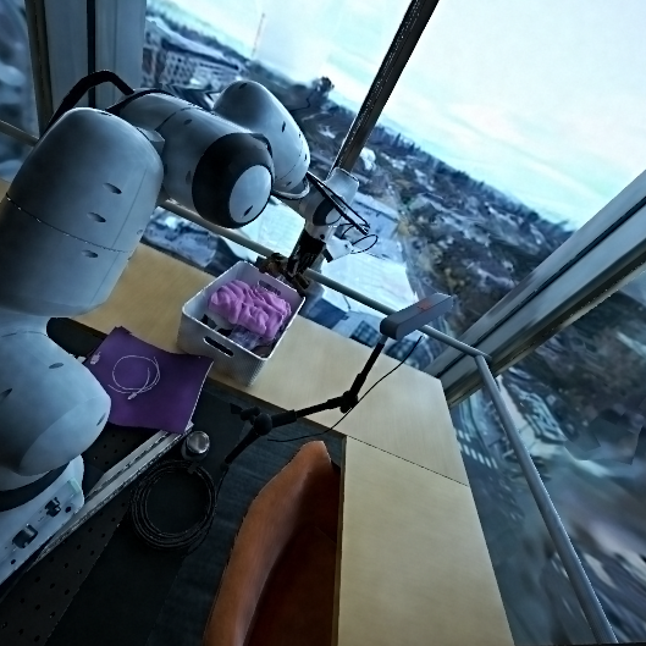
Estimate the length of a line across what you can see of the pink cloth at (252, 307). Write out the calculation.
Actual size ~ 23.8 cm
Edges: (217, 290), (281, 322)
Size in the image = sqrt((281 - 217)**2 + (322 - 290)**2) = 72 px
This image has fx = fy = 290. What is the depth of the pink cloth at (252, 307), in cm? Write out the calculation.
Depth = focal length * actual size / size in the image = 290 * 23.8 / 72 = 95.9 cm
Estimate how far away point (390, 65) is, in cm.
78.8
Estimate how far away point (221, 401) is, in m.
0.825
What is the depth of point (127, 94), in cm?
33.4
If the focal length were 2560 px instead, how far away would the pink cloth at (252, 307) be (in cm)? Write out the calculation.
Depth = focal length * actual size / size in the image = 2560 * 23.8 / 72 = 846.2 cm
